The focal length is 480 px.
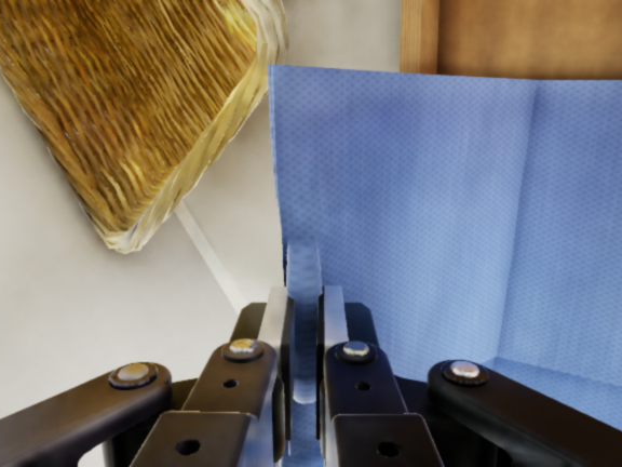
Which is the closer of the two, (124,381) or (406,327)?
(124,381)

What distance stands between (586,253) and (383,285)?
0.075m

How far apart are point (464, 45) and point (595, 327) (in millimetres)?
113

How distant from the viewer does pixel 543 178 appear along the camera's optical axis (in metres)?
0.167

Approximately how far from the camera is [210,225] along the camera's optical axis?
0.995 ft

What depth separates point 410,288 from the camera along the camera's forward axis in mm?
158

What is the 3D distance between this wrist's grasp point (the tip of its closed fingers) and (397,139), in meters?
0.060

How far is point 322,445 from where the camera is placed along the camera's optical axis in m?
0.088

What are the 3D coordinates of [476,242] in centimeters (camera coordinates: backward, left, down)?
(-16.8, -5.9, 0.3)

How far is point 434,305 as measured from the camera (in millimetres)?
164

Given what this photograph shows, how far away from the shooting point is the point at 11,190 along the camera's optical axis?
0.251 m

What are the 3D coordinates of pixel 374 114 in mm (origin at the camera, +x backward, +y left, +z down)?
(-137, -18, -34)

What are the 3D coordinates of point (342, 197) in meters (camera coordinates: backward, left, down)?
(-0.135, -0.009, -0.010)

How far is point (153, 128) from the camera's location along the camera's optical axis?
30.5 cm

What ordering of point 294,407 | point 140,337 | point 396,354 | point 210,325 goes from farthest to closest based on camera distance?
point 210,325
point 140,337
point 396,354
point 294,407

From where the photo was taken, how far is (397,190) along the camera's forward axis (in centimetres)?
14.8

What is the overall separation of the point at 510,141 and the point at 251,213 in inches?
6.20

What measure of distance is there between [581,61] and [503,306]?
91 mm

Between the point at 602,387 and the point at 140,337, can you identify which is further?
the point at 140,337

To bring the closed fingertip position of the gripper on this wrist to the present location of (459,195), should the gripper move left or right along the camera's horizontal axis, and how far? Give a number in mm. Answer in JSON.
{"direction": "right", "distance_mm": 51}

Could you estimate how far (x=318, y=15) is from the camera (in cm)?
22.7

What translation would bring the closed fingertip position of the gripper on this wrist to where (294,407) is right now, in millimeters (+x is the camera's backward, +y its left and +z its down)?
(-5, 4, 26)

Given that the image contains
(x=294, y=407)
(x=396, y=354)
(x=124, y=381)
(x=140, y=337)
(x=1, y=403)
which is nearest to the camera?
(x=124, y=381)

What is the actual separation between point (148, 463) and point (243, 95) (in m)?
0.154

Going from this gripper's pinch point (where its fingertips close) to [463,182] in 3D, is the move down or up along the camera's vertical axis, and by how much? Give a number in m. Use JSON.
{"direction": "up", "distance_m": 0.041}

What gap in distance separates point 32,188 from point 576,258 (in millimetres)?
262

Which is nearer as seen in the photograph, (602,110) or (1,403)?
(602,110)
